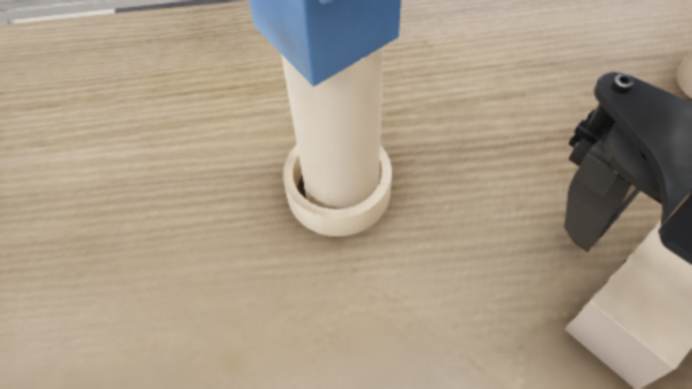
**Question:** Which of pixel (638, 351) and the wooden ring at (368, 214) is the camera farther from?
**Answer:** The wooden ring at (368, 214) lies farther out.

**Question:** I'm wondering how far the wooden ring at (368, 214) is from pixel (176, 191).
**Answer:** They're about 84 millimeters apart.

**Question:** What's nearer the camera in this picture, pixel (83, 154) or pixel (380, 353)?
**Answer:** Pixel (380, 353) is the nearer one.

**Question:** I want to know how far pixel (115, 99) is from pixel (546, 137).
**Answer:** Around 198 millimeters.

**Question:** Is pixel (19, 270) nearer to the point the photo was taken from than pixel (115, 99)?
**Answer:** yes

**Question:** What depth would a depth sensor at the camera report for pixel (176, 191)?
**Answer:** Close to 240 millimeters.

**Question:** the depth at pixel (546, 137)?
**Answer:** Around 248 millimeters.

